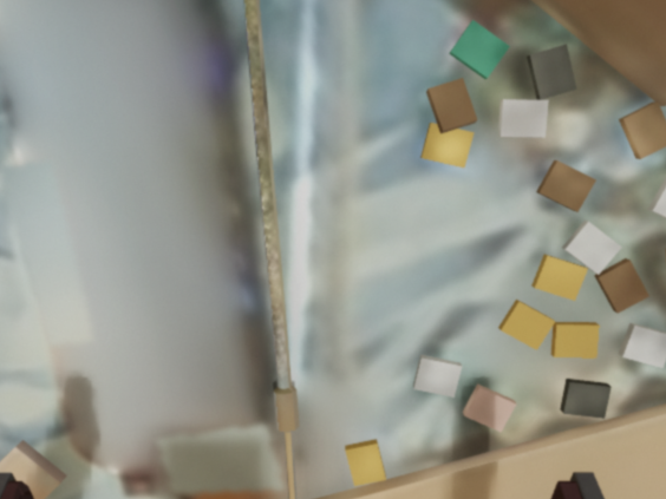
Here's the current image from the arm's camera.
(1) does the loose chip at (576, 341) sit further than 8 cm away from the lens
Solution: Yep.
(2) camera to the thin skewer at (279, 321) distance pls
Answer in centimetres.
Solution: About 15.5 cm from the camera.
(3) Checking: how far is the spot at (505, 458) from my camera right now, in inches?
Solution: Estimated at 6.3 in.
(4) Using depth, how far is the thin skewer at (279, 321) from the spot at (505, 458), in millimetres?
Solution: Around 69 mm.
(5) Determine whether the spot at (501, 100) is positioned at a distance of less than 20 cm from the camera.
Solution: Yep.
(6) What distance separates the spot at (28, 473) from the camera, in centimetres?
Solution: Depth: 16.7 cm.
